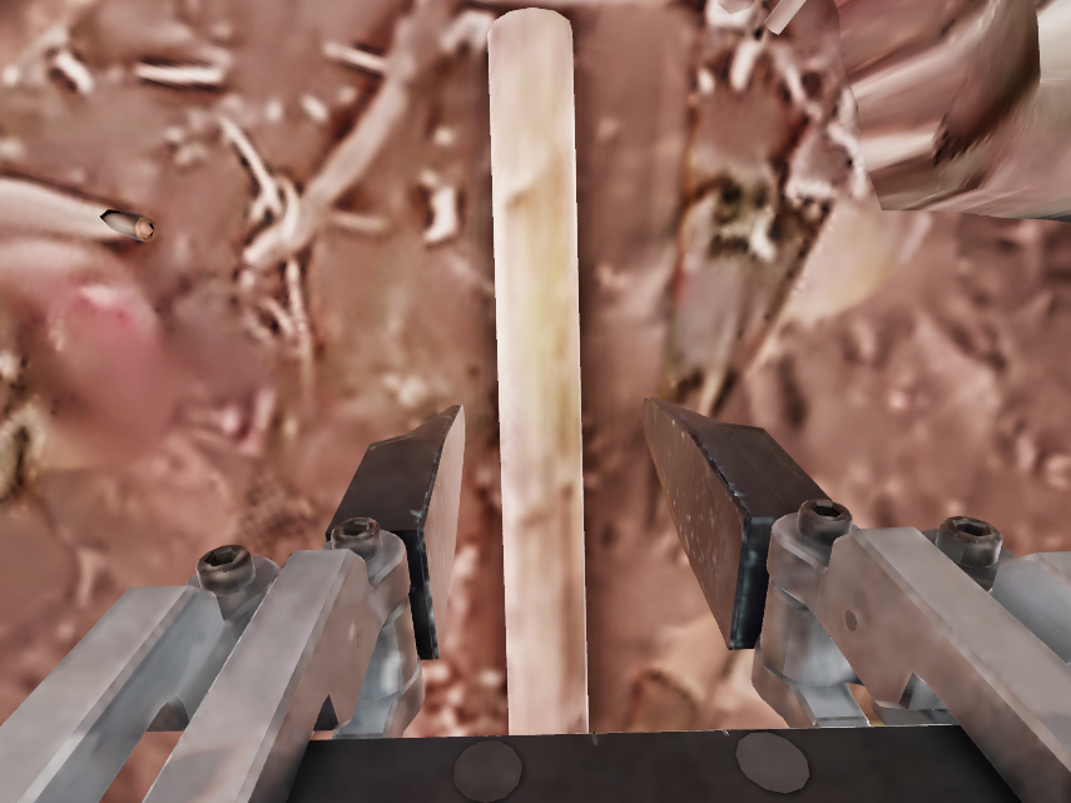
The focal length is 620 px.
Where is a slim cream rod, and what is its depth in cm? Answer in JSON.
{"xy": [549, 536], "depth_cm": 13.1}
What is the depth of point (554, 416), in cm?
13.0
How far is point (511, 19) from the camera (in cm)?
12.6
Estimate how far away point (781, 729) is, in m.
0.044
